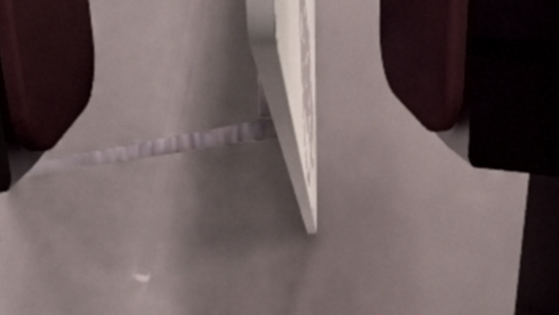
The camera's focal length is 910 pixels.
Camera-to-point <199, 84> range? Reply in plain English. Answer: 42.2 cm.
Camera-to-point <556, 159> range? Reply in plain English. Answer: The depth is 11.4 cm.
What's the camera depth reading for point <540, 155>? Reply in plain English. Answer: Close to 11.5 cm.
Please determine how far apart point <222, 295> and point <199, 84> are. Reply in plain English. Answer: I'd say 9.8 cm.
